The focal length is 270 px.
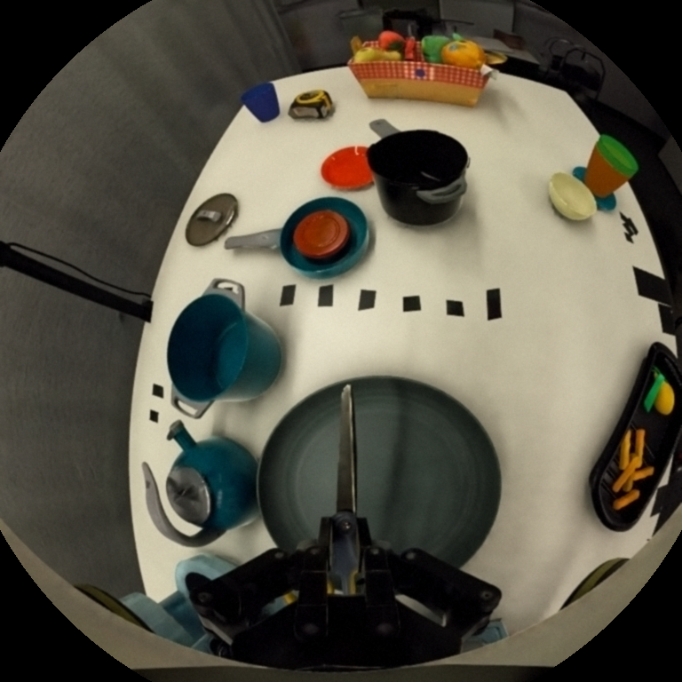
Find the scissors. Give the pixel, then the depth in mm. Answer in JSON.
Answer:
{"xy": [344, 511], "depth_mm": 154}

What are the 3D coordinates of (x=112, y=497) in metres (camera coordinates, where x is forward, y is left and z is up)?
(0.514, 0.708, -0.485)

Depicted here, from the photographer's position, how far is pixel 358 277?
31.3cm

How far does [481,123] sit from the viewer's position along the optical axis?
0.331 meters

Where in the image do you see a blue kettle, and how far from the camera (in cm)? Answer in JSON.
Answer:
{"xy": [238, 476], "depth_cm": 25.0}

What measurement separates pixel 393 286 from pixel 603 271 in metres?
0.318

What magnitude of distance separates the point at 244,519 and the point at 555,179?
24.27 inches

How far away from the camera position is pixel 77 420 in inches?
18.17

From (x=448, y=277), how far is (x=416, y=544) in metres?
0.308

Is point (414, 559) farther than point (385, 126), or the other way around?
point (385, 126)

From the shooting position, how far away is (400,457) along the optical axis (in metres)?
0.255

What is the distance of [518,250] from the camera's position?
10.89 inches

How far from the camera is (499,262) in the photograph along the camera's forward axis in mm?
280

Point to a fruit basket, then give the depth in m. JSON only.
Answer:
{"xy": [386, 76], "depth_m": 0.325}

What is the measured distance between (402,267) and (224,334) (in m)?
0.244

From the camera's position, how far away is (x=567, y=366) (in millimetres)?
237

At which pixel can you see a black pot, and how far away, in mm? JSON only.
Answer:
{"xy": [426, 166], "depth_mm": 305}

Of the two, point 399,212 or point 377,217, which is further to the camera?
point 377,217

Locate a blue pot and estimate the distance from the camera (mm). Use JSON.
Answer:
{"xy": [234, 364], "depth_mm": 323}

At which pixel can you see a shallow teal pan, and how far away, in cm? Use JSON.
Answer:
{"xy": [360, 228], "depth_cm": 32.4}

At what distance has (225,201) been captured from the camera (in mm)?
387

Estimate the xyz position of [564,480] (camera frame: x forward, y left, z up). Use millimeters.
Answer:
(208, -263, -165)
